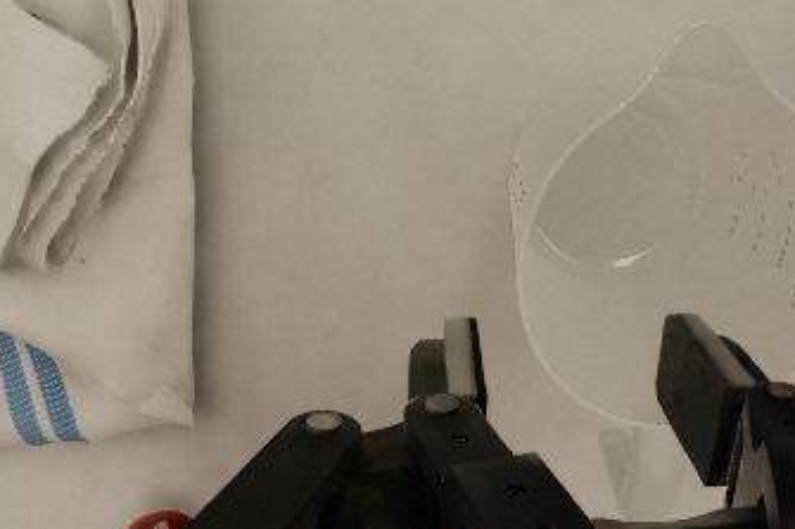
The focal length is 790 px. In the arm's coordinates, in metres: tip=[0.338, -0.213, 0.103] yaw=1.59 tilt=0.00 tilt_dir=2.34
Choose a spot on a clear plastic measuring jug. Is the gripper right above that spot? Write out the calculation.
Clear plastic measuring jug: at (758, 186)
Going straight down, the gripper lands at: (529, 257)
Error right in the image: about 0.065 m
Error up in the image: about 0.027 m
Image right, in the arm's axes = (cos(yaw), sin(yaw)) = (cos(1.59), sin(1.59)) = (-0.019, 1.000)
Image up, in the arm's axes = (-sin(yaw), cos(yaw)) = (-1.000, -0.019)
Move = error right * image right + error up * image up = 0.065 * (-0.019, 1.000) + 0.027 * (-1.000, -0.019) = (-0.028, 0.064) m
Target = tip + move = (0.338, -0.213) + (-0.028, 0.064) = (0.310, -0.149) m
Distance to move = sqrt((-0.028)^2 + 0.064^2) = 0.070 m
Lined up (within 0.02 m)? 0.070 >= 0.02, so no
